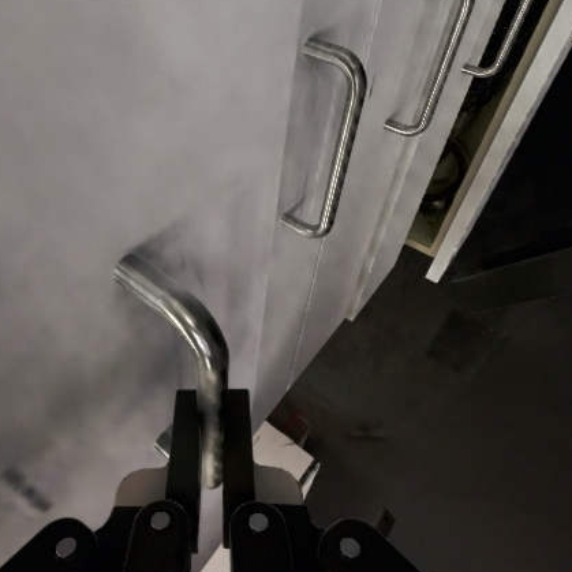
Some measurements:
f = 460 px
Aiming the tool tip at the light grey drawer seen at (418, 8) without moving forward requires 129 millimeters right and 123 millimeters up.
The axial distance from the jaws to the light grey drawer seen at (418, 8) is 223 millimeters.
